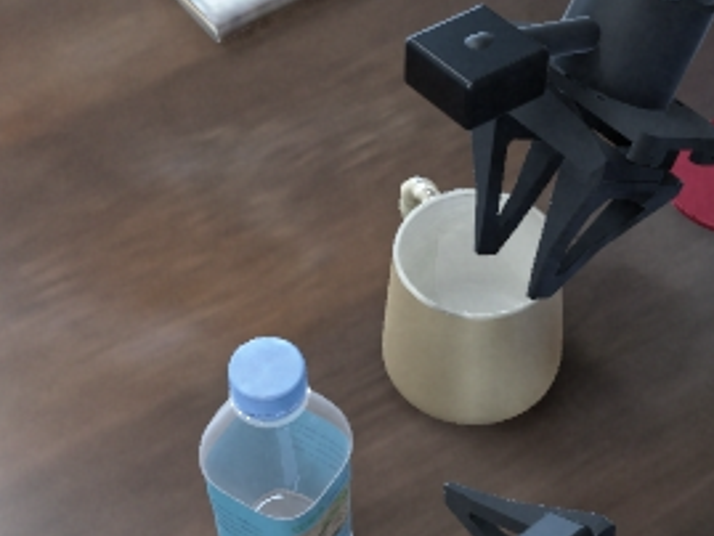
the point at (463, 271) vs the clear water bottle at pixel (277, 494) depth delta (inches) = 8.0
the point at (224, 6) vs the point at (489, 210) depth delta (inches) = 10.5
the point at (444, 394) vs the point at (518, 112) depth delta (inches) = 4.2
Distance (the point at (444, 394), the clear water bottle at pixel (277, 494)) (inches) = 6.5
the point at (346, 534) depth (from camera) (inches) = 28.1
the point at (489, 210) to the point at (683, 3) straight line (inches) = 5.1
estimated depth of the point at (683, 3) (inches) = 25.3
